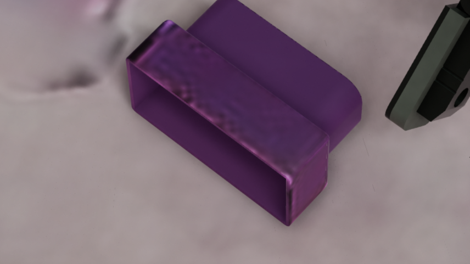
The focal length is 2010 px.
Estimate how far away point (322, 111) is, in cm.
58.4
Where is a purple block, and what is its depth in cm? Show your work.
Position in the image: (241, 112)
Edge pixels: (154, 29), (328, 160)
Span in pixels = sqrt((328 - 154)**2 + (160 - 29)**2) = 218 px
Physical span ~ 6.5 cm
Depth = focal length * physical span / span in pixels = 2010 * 6.5 / 218 = 59.9 cm
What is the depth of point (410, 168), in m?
0.605
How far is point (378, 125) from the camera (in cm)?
61.3
